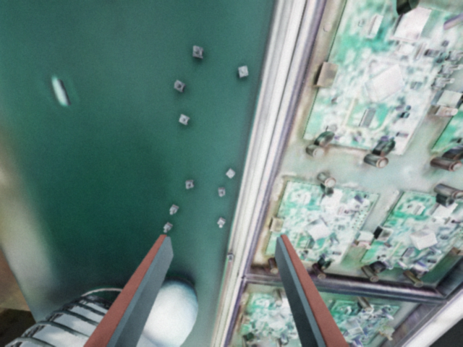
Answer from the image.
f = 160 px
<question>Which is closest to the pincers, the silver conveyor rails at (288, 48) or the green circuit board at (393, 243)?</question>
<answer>The silver conveyor rails.</answer>
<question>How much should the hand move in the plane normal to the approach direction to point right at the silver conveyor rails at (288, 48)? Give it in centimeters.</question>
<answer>Right: 4.6 centimetres / up: 13.6 centimetres.</answer>
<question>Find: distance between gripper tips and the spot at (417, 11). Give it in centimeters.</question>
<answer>~20.8 centimetres.</answer>
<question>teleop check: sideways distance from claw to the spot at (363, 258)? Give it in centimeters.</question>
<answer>Right: 16.8 centimetres.</answer>
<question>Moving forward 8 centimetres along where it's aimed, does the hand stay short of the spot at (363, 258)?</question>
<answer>No.</answer>
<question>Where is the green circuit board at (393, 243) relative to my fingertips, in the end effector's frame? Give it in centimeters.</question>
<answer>Right: 19.5 centimetres / down: 4.8 centimetres / forward: 3.8 centimetres.</answer>
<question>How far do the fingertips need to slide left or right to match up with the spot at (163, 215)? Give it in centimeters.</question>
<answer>Left: 6.6 centimetres.</answer>
